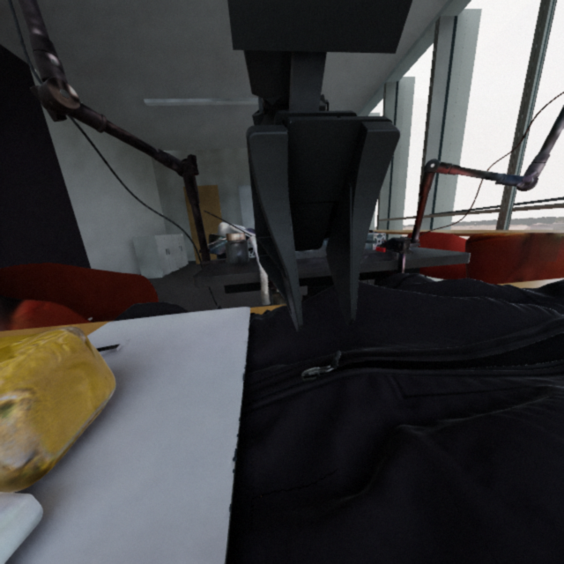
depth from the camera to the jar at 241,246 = 499 mm
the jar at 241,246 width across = 56 mm
